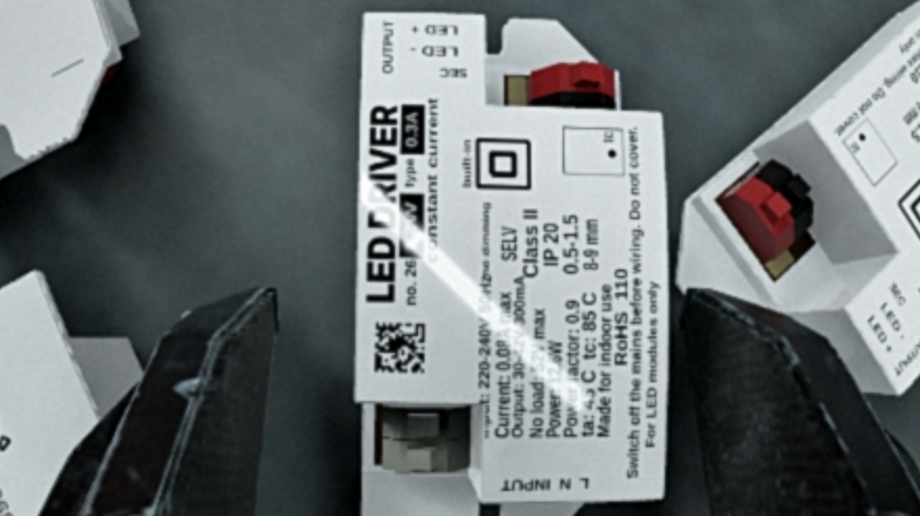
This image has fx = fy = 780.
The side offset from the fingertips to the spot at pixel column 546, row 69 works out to 1.0 centimetres to the right.
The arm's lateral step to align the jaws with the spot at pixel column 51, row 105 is 6.0 centimetres to the left.
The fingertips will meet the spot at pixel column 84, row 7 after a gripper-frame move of 5.6 centimetres to the left, 3.8 centimetres up and 1.4 centimetres forward.
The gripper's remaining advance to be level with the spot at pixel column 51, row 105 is 0.5 centimetres.
